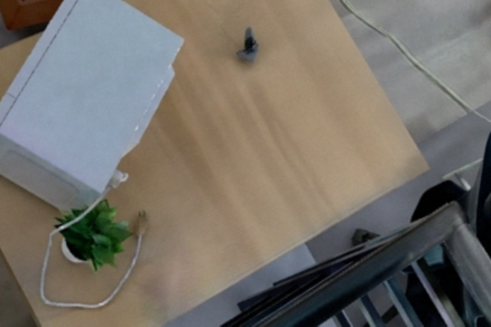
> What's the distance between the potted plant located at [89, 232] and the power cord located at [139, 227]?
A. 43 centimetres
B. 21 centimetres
B. 21 centimetres
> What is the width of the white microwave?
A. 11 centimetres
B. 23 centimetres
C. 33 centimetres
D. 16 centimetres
C. 33 centimetres
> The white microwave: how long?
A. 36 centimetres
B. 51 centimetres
B. 51 centimetres
